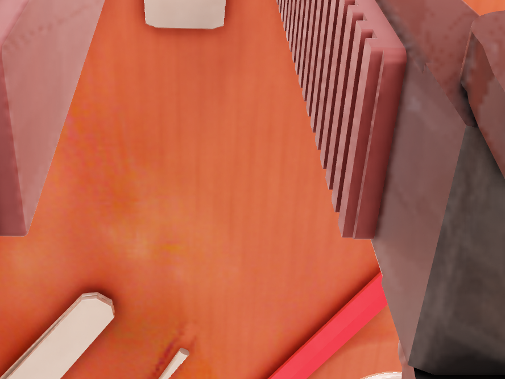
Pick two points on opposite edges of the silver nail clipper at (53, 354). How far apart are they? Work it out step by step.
Real size: about 1.3 cm
Opposite edges: (38, 339), (68, 369)
Apparent size = sqrt((68 - 38)^2 + (369 - 339)^2) = 42 px
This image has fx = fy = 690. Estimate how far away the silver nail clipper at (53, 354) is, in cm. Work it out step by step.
Depth = focal length * real size / apparent size = 690 * 1.3 / 42 = 21.4 cm
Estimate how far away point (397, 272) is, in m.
0.06
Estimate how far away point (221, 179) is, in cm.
17.7
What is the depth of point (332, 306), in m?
0.20
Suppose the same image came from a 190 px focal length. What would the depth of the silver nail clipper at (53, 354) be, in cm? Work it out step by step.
Depth = focal length * real size / apparent size = 190 * 1.3 / 42 = 5.9 cm
